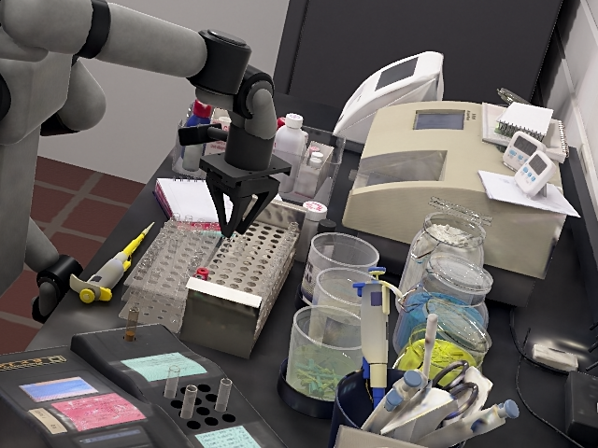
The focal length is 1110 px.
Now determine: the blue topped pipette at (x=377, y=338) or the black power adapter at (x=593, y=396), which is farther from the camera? The black power adapter.
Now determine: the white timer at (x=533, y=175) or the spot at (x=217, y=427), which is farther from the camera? The white timer at (x=533, y=175).
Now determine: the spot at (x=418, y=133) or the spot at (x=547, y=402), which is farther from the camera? The spot at (x=418, y=133).
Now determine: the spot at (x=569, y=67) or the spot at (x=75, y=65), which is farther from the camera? The spot at (x=569, y=67).
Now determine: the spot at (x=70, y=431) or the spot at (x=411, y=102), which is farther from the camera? The spot at (x=411, y=102).
